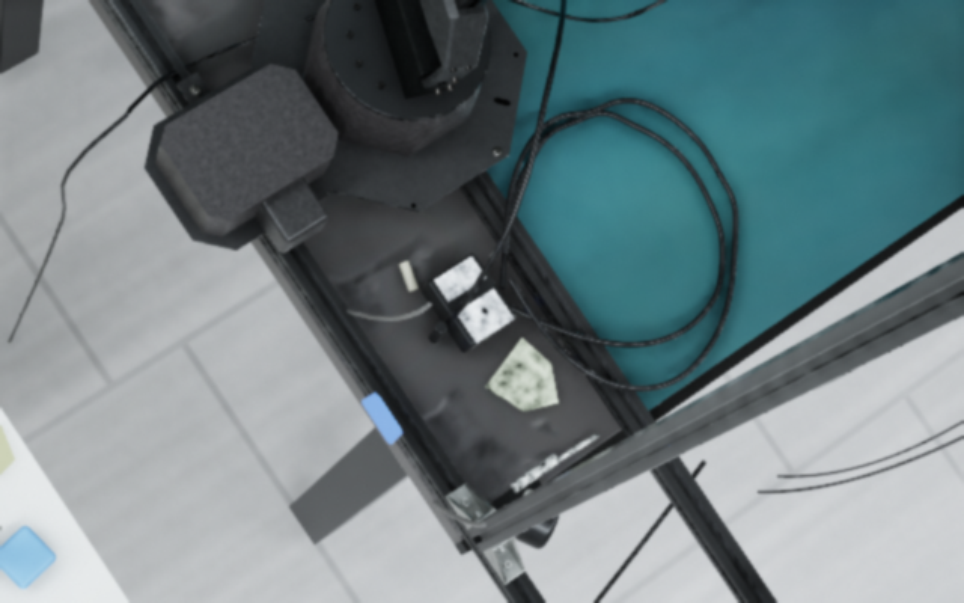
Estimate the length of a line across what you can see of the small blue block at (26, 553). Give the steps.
Real size ≈ 3.5 cm
Endpoints: (6, 575), (41, 539)
Size in the image = √((41 − 6)² + (575 − 539)²) = 50 px
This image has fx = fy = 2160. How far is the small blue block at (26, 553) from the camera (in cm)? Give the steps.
Depth = focal length × real size ÷ size in the image = 2160 × 3.5 ÷ 50 = 151.2 cm
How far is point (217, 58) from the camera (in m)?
1.648
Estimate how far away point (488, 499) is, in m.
1.620
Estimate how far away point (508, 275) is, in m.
1.662
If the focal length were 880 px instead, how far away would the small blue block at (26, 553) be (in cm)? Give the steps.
Depth = focal length × real size ÷ size in the image = 880 × 3.5 ÷ 50 = 61.6 cm
